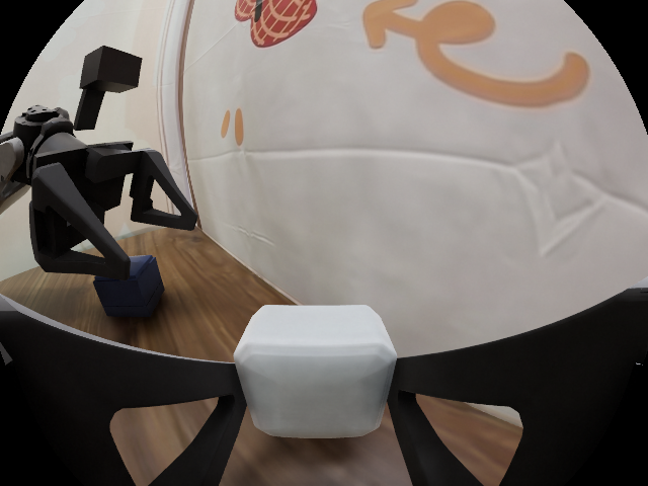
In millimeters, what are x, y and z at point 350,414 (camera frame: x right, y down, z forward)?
(9, 57, 64)

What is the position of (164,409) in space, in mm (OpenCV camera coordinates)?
(-114, 119, 110)

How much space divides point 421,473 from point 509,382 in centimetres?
3.8

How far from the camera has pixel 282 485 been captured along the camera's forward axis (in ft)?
0.258

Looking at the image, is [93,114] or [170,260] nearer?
[93,114]

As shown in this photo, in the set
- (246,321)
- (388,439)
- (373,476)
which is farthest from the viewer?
(246,321)

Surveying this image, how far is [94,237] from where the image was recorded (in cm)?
7.8

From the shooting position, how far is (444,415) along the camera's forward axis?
11.8 centimetres

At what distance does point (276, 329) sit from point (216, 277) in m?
0.260

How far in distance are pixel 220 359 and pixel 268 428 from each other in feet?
0.404

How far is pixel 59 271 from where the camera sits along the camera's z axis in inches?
2.95

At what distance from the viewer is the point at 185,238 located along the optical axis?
1.389 ft

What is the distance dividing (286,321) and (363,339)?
0.025 metres

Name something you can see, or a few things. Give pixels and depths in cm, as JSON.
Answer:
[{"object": "white ring box", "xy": [331, 353], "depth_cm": 5.9}]

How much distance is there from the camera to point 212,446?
4.1 centimetres

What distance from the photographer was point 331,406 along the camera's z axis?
0.062 metres

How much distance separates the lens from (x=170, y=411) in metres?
0.111

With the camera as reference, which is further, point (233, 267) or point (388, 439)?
point (233, 267)
